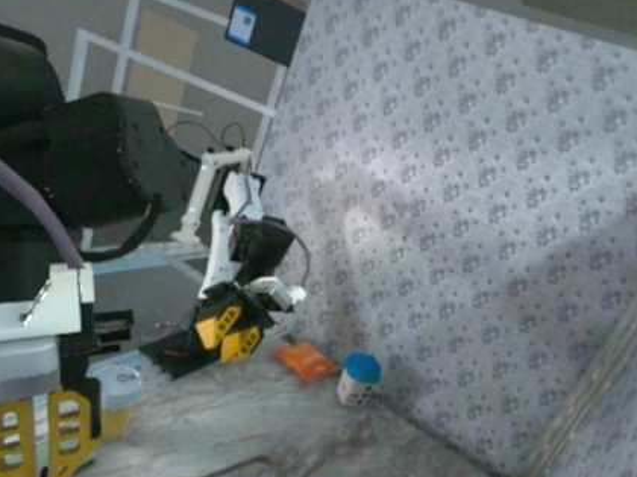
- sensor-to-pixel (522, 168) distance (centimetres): 89
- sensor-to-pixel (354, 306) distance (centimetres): 111
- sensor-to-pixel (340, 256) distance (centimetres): 113
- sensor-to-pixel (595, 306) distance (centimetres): 82
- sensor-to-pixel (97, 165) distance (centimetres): 24
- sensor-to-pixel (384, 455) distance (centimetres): 86
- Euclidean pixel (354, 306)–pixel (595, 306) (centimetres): 57
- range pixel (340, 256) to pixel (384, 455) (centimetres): 50
